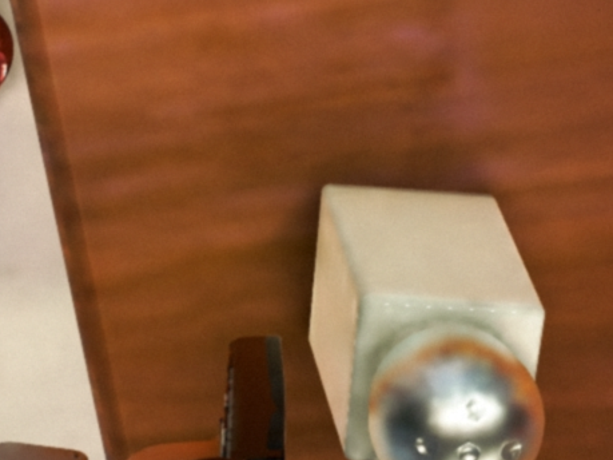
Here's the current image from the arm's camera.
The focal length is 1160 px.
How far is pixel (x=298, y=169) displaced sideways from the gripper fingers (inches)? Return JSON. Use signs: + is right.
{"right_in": -1.0}

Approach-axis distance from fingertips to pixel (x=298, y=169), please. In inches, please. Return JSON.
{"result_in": 2.8}

